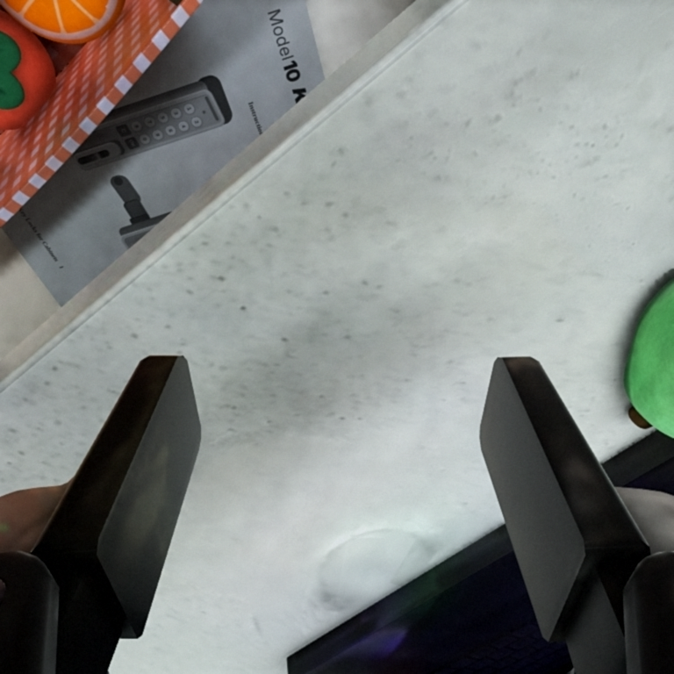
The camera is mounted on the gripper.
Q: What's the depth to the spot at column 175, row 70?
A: 10.4 inches
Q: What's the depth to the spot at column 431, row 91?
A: 5.6 inches
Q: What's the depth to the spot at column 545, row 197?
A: 6.6 inches
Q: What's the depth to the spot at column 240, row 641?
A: 12.9 inches
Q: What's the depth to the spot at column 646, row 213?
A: 7.1 inches
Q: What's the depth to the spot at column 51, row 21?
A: 8.2 inches
